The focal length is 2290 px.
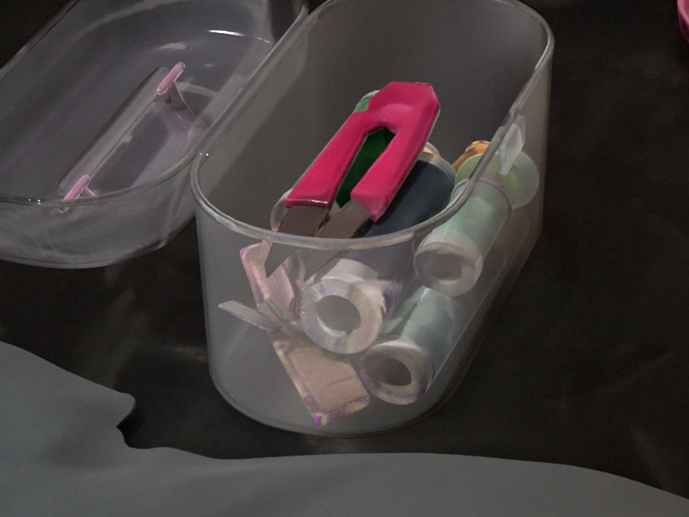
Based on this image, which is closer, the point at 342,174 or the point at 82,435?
the point at 82,435

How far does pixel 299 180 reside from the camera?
56.8cm

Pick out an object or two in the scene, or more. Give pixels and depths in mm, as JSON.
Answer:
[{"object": "pink thread snips", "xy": [400, 100], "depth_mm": 591}]

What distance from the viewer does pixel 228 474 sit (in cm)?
50.2

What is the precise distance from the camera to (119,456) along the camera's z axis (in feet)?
1.705

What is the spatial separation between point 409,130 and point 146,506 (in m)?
0.137

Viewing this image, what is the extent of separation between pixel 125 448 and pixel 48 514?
42 mm

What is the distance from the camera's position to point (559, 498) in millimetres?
494

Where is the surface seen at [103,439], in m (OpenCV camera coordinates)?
(-0.055, 0.042, 0.523)

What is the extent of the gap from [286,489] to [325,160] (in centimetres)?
10.3

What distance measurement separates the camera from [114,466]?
0.515 m

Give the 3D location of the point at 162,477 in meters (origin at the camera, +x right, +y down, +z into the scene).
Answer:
(-0.040, 0.048, 0.501)

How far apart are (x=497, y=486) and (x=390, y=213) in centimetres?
8.2

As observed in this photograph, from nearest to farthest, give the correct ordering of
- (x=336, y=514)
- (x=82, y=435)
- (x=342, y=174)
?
1. (x=336, y=514)
2. (x=82, y=435)
3. (x=342, y=174)

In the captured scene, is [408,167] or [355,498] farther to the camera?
[408,167]

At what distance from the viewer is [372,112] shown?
0.586 m

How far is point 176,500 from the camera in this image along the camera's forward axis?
0.488 meters

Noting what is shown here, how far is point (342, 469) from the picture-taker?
0.506m
